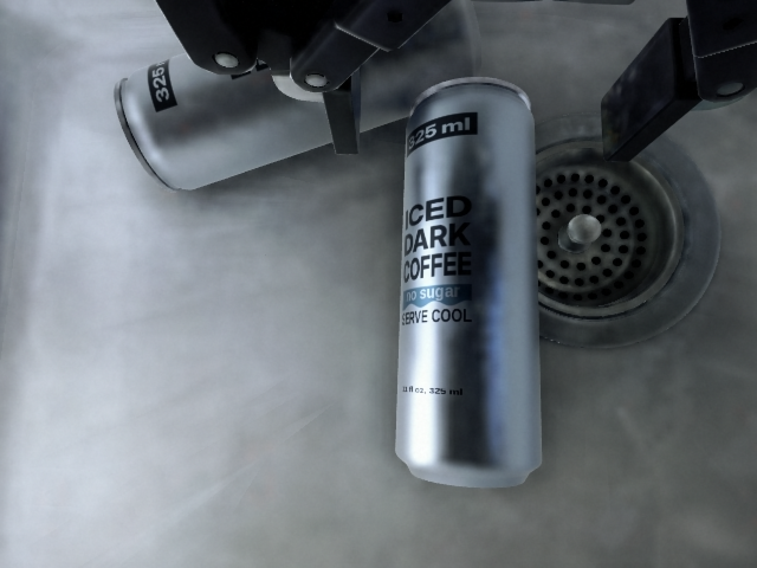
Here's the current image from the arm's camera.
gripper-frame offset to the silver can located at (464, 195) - 0 mm left, 10 mm down, 24 mm forward
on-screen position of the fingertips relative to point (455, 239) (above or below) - above
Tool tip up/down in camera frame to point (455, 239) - down
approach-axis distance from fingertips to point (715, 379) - 68 mm
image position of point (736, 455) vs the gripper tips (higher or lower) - lower
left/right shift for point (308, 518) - 65 mm left
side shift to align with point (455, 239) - 4 mm left
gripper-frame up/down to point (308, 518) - 141 mm down
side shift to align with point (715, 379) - 116 mm right
